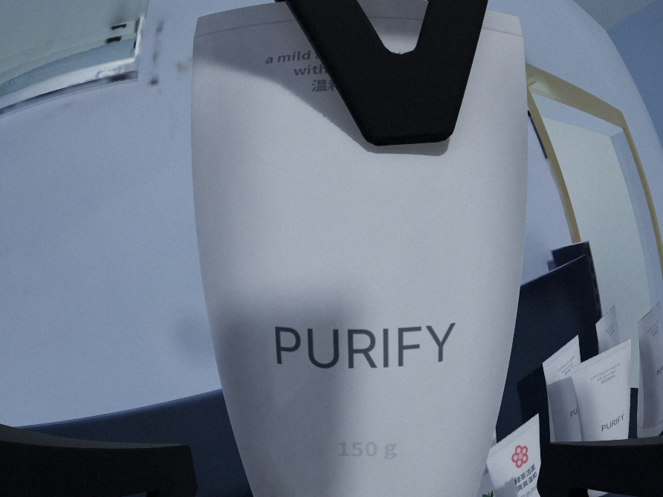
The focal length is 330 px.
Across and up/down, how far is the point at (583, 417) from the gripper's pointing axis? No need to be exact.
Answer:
20 cm right / 8 cm down
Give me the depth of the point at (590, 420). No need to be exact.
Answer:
22 cm
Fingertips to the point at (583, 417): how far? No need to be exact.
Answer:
28 cm
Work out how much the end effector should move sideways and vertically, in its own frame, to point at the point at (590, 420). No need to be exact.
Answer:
21 cm right / 8 cm down
